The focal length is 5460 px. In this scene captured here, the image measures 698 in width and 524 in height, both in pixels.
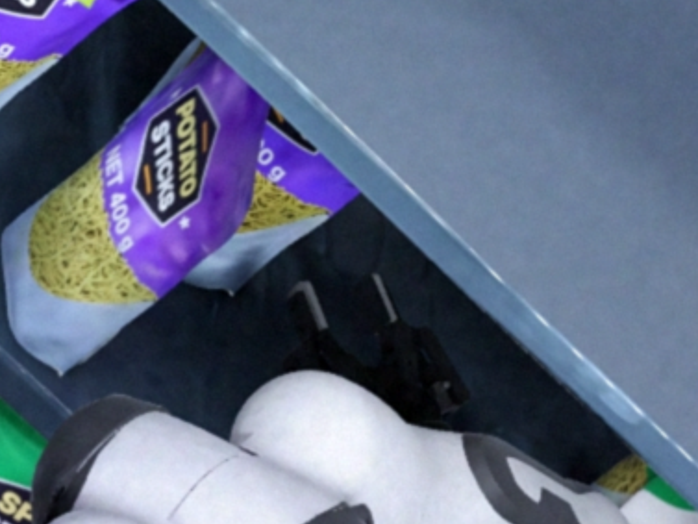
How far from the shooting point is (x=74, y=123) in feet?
12.558

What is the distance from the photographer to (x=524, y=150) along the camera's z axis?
3506 millimetres

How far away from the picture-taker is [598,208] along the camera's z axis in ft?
11.540

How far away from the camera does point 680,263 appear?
11.592 feet

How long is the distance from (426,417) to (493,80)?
10.63 inches

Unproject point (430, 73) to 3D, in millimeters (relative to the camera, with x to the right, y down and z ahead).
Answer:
(52, -121, 3492)

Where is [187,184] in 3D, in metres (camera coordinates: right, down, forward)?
(-0.105, -0.051, 3.572)

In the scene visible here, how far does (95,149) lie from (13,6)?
0.232 meters

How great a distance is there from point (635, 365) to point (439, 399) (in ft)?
0.852

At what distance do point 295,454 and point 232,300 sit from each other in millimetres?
642

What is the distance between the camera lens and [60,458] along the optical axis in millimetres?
3156

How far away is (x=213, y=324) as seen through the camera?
3802 millimetres

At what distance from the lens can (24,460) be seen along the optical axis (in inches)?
151.59

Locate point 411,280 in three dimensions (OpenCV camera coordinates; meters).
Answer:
(0.045, 0.013, 3.931)

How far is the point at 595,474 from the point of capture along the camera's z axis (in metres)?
3.933

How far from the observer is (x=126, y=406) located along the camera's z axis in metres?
3.177

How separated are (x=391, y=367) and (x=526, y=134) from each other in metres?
0.239

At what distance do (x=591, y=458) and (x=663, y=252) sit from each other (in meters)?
0.436
